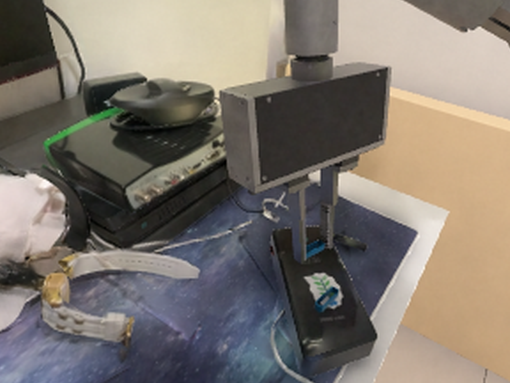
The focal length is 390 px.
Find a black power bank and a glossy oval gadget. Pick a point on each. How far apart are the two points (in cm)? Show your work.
Black power bank: at (317, 343), depth ≈ 35.3 cm
Glossy oval gadget: at (158, 100), depth ≈ 48.8 cm
Gap across the image ≈ 30.7 cm
Depth gap = 48.8 − 35.3 = 13.5 cm
Distance = √(gap across the image² + depth gap²) = √(30.7² + 13.5²) = 33.5 cm
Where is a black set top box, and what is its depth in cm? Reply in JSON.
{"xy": [158, 171], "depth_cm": 43.8}
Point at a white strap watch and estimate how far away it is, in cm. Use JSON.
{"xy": [62, 320], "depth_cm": 35.4}
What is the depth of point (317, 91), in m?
0.320
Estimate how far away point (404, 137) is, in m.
1.003
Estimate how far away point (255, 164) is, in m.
0.306
